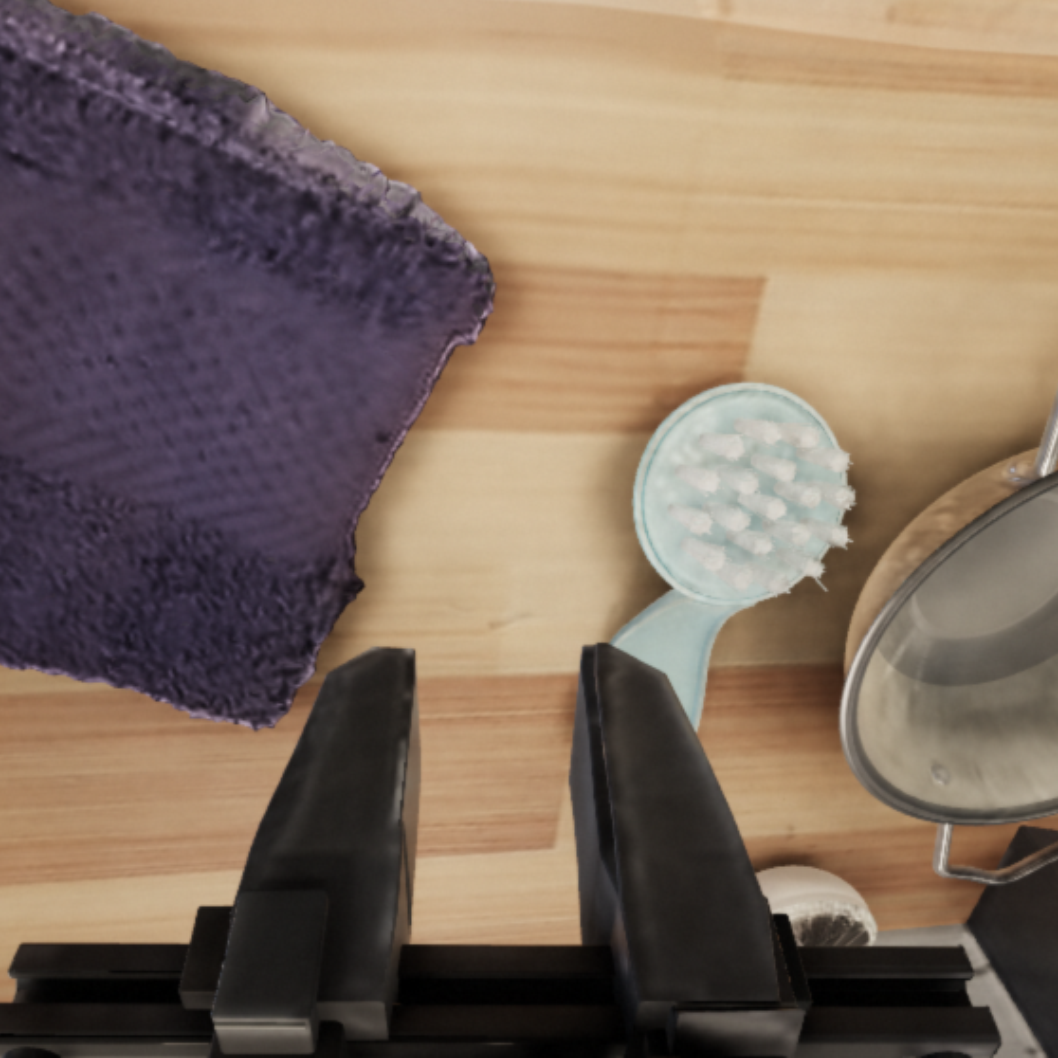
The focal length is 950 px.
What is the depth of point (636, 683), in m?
0.123
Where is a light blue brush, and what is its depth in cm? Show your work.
Location: (776, 469)
Edges: (639, 463), (780, 593)
Size in pixels = sqrt((780 - 639)^2 + (593 - 463)^2) = 192 px
Actual size: about 3.3 cm
Depth = focal length * actual size / size in pixels = 950 * 3.3 / 192 = 16.3 cm
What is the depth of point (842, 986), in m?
0.102
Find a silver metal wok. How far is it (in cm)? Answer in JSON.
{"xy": [1022, 715], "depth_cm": 22.2}
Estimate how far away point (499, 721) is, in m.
0.216
